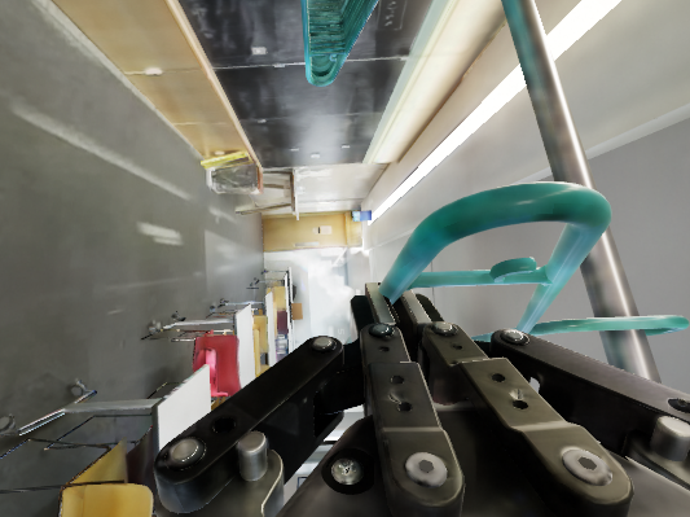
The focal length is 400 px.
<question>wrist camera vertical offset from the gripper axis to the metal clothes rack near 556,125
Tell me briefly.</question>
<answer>2.6 inches up in the wrist view.</answer>
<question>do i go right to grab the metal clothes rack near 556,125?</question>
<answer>yes</answer>
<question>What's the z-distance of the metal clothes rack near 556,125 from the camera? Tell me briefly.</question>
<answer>12.9 inches, roughly.</answer>
